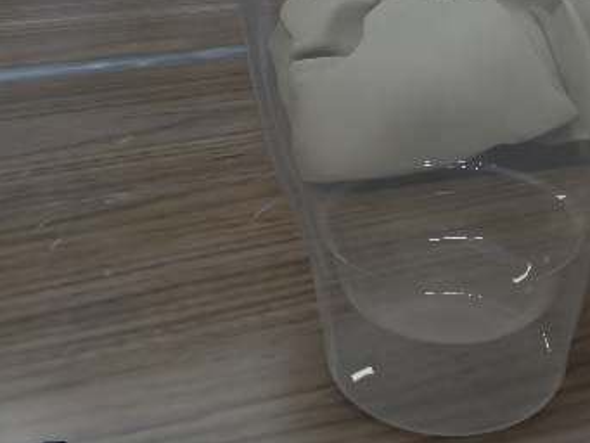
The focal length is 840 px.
the spot at (2, 194) depth (from camera) ... 31.4 cm
the clear cup at (513, 33) depth ... 12.8 cm
the spot at (314, 430) distance from viewpoint ... 19.8 cm
the spot at (30, 360) distance from viewpoint ... 22.8 cm
est. distance the clear cup at (513, 33) to the spot at (314, 430) ... 10.8 cm
